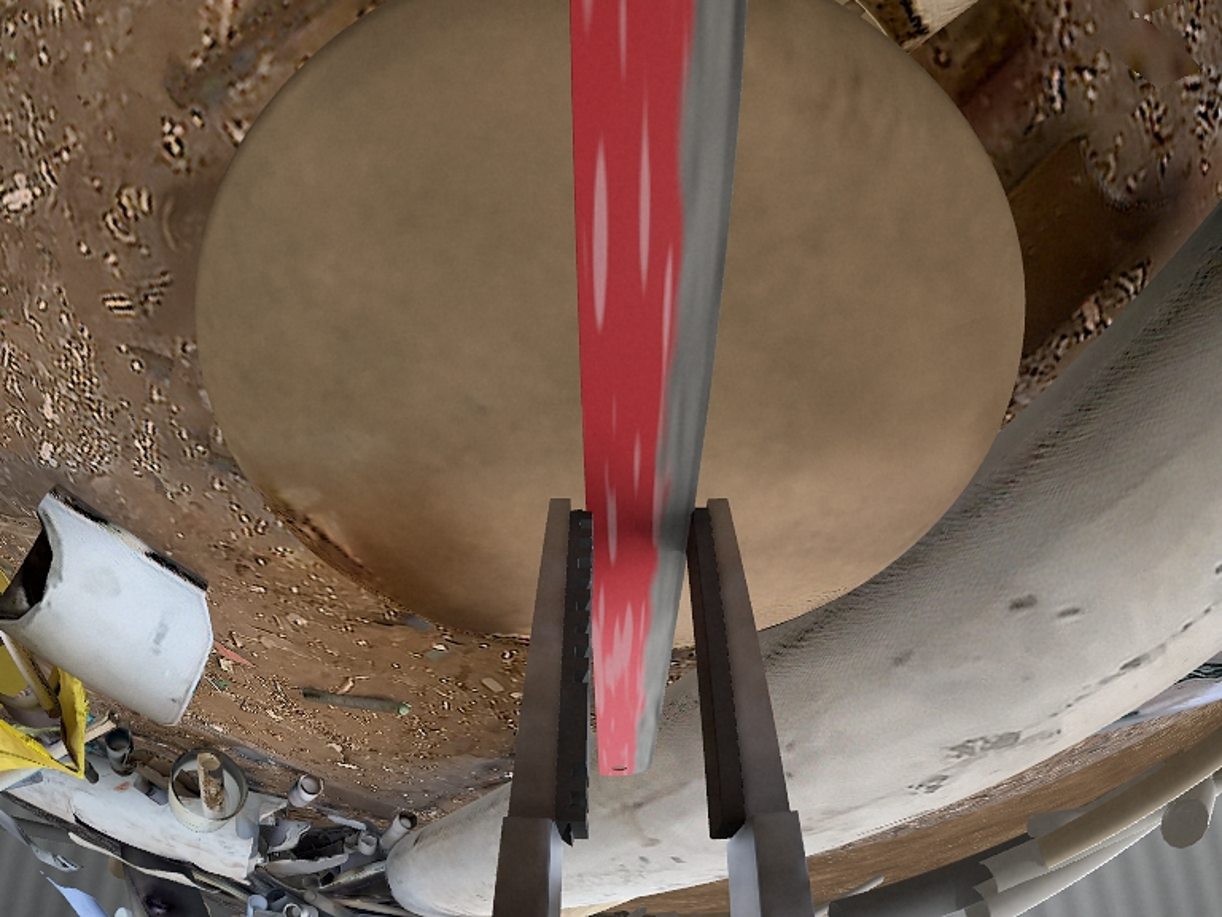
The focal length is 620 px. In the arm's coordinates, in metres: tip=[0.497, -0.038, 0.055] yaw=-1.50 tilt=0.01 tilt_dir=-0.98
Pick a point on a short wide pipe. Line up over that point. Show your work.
Short wide pipe: pixel (61, 589)
Where the gripper would land: (635, 476)
Offset right in the image ≈ -0.246 m
Offset up in the image ≈ -0.087 m
Image right, in the arm's axes = (cos(yaw), sin(yaw)) = (cos(-1.50), sin(-1.50)) = (0.071, -0.997)
Image up, in the arm's axes = (-sin(yaw), cos(yaw)) = (0.997, 0.071)
Move = offset right × image right + offset up × image up = -0.246 × (0.071, -0.997) + (-0.087) × (0.997, 0.071) = (-0.104, 0.239) m
Goal = tip + move = (0.497, -0.038) + (-0.104, 0.239) = (0.393, 0.201) m
Length of the move = √((-0.104)² + 0.239²) = 0.261 m
Lined up before the move (within 0.02 m)? 0.261 ≥ 0.02, so no
